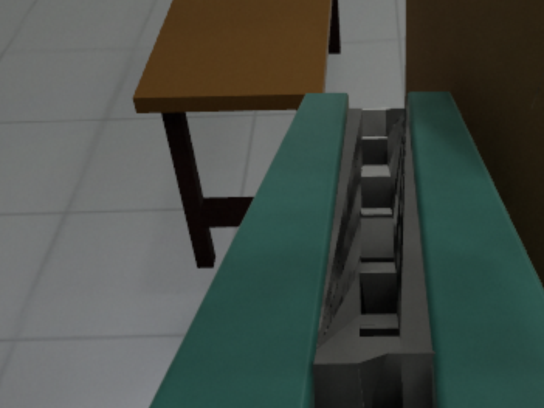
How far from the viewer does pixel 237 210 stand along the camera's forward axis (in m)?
1.635

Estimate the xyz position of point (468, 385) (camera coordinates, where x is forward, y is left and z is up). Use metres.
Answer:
(0.034, -0.008, -0.008)

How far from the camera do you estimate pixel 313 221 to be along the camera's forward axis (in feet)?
0.165

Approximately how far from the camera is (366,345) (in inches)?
1.49

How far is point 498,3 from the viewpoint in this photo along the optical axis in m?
0.067

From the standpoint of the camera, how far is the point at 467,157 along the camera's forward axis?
0.193 feet

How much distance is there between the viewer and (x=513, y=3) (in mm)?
64

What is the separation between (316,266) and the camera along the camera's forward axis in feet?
0.147

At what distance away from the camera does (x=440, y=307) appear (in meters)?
0.040

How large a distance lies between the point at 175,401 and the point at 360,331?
0.43 inches

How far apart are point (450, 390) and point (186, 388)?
1.1cm

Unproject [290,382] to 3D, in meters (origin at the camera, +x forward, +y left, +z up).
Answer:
(0.035, -0.001, -0.008)

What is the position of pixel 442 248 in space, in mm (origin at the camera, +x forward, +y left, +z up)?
(46, -10, -3)

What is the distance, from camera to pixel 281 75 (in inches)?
56.52
